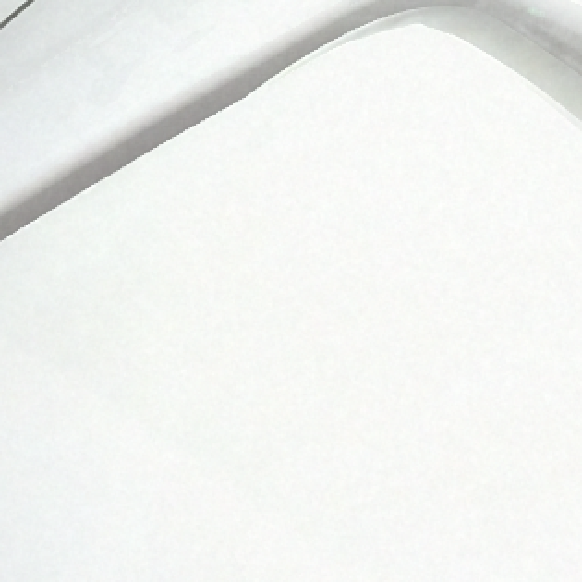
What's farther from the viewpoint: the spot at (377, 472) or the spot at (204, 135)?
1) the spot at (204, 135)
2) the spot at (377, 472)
1) the spot at (204, 135)
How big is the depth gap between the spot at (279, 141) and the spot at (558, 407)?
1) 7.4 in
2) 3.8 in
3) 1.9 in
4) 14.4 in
2) 3.8 in
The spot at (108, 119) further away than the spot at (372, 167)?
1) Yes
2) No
1) Yes
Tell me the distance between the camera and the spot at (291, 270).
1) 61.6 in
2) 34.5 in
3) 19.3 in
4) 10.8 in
4) 10.8 in
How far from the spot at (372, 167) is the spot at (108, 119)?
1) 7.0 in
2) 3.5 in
2) 3.5 in
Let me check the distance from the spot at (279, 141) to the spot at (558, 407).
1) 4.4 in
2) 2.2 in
1) 4.4 in
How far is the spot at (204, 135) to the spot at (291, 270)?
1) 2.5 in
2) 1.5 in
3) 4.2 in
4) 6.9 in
1) 2.5 in
